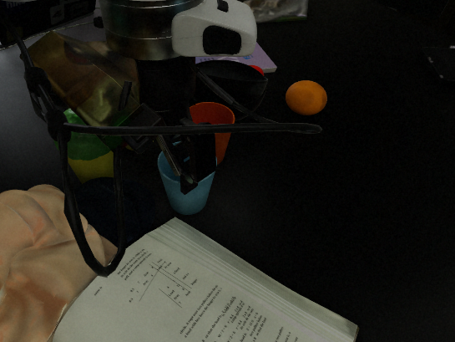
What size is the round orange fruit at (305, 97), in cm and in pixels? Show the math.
Physical size ≈ 7.5 cm
Opposite edges: (285, 97), (327, 97)
Size in the image = 327 - 285 = 42 px
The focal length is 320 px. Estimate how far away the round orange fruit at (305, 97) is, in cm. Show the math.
Distance = focal length × physical size / size in the image = 320 × 7.5 / 42 = 57.1 cm
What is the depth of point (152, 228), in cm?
43.8
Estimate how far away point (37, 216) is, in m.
0.353
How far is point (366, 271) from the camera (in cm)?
39.9
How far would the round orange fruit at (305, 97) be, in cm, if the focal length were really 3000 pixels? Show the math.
Distance = focal length × physical size / size in the image = 3000 × 7.5 / 42 = 535.7 cm
